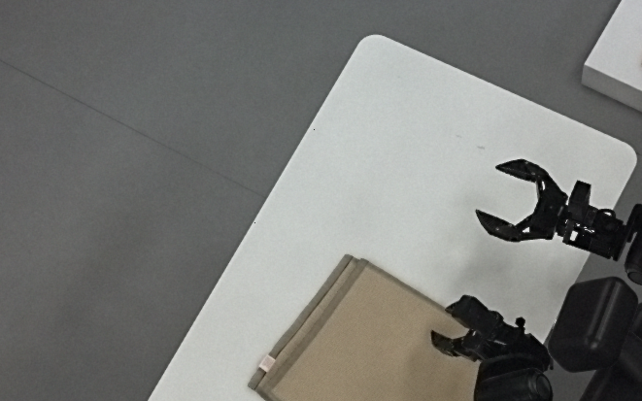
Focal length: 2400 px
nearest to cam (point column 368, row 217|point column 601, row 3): point column 368, row 217
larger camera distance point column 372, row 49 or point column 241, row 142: point column 241, row 142
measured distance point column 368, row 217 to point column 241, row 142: 1.02 m
